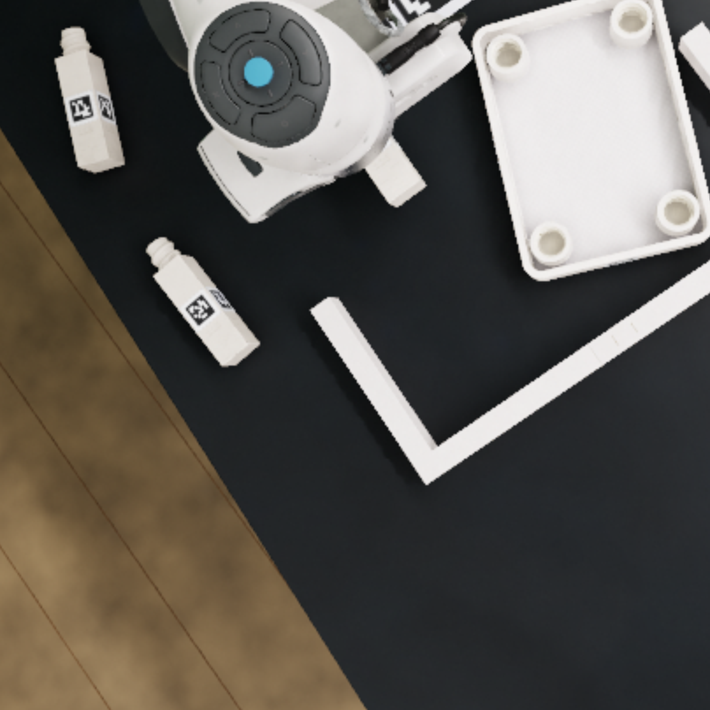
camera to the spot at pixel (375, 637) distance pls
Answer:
Approximately 851mm
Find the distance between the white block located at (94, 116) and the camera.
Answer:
Approximately 877mm
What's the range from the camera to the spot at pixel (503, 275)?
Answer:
Approximately 820mm
